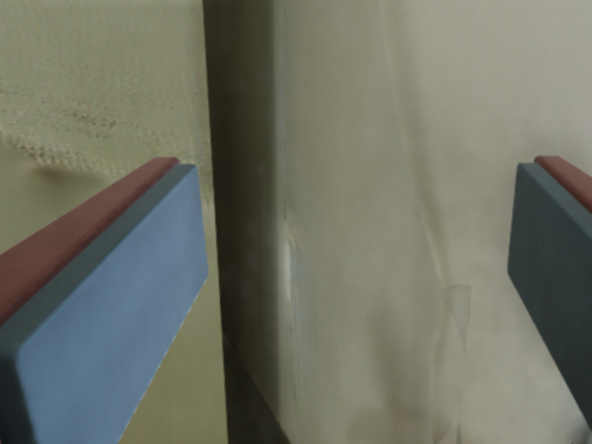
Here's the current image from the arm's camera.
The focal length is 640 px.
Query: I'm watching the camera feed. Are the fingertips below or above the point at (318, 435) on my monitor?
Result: above
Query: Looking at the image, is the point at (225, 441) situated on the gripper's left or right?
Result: left
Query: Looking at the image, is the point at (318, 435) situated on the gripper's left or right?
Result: left
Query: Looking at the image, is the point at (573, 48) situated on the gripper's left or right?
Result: right
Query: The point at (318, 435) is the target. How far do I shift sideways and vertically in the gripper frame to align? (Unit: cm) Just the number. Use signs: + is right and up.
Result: [-1.8, -13.8]
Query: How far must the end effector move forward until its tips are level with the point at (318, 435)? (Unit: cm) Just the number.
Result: 12.1
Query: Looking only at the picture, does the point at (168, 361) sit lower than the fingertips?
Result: yes
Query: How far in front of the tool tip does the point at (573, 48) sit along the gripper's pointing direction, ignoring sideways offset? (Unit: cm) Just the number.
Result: 2.3
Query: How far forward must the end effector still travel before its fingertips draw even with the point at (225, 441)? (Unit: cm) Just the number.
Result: 12.4
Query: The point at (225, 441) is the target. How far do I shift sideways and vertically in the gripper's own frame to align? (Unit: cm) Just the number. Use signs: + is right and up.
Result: [-5.9, -14.3]
